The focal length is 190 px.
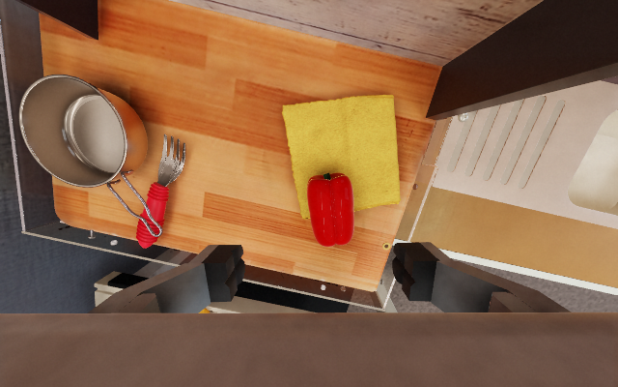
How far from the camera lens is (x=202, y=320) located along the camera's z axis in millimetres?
38

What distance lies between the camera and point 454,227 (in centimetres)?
30.0

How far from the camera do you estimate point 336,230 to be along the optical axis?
17.5 cm

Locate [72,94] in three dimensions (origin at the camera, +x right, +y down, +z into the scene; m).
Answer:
(-0.240, -0.101, 0.195)

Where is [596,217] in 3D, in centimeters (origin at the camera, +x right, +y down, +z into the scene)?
(28.5, 2.3, 19.0)

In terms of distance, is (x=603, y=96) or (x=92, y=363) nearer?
(x=92, y=363)

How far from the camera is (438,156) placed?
0.18m

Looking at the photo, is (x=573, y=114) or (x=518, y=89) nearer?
(x=518, y=89)

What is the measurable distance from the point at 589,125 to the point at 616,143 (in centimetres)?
15.7

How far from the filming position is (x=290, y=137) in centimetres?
19.6

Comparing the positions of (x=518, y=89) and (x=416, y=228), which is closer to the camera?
(x=518, y=89)

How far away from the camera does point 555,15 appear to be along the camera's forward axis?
0.315 ft

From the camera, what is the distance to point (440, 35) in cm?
14.6

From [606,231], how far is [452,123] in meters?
0.37

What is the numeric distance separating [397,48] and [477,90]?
0.265 ft

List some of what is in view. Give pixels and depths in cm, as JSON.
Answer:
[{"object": "red bell pepper", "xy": [337, 209], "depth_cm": 16.9}, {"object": "silver metal pan", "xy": [73, 114], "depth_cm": 20.6}, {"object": "red handled fork", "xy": [156, 198], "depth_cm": 20.8}, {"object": "white cupboard", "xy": [528, 272], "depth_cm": 31.2}]

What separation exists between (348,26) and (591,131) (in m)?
0.24

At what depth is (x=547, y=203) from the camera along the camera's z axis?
0.19m
